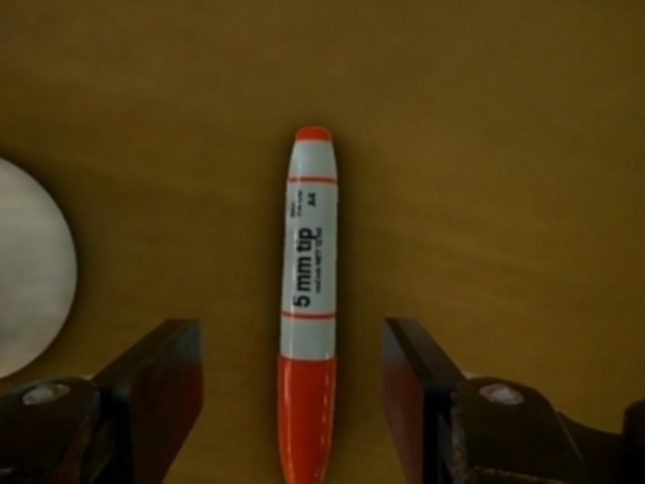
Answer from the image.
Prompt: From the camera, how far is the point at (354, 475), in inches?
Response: The depth of the point at (354, 475) is 6.8 in.

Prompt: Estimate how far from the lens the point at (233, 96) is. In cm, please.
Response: The camera is separated from the point at (233, 96) by 16.2 cm.

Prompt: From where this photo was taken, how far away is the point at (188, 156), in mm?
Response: Measured from the camera, the point at (188, 156) is 163 mm away.

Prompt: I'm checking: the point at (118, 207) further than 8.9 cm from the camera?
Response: yes

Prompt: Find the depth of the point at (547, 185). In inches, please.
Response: In this image, the depth of the point at (547, 185) is roughly 6.6 in.

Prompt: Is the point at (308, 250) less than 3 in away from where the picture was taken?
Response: no

